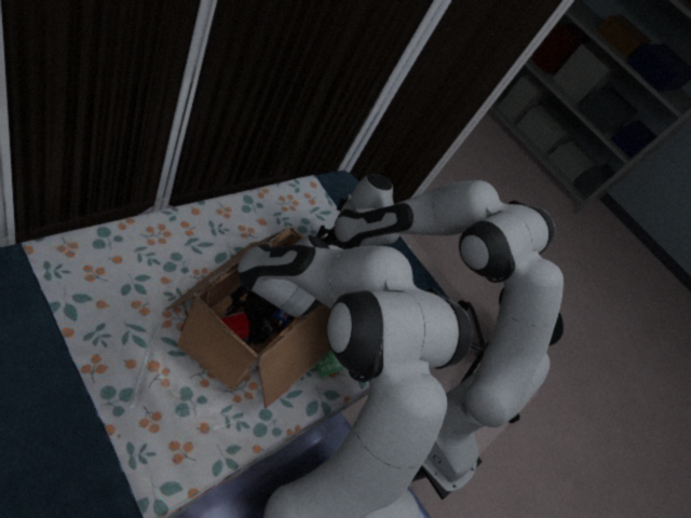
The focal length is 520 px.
From where the picture was taken, pixel (x=65, y=40) is about 128 centimetres away.
Pixel (x=515, y=245) appears at a camera distance of 97 centimetres.
As the crow flies, pixel (x=515, y=245) to pixel (x=217, y=186) is 154 centimetres.
In this image, the depth of pixel (x=50, y=269) is roughly 121 centimetres.
In this image, the depth of pixel (x=271, y=5) is roughly 162 centimetres.
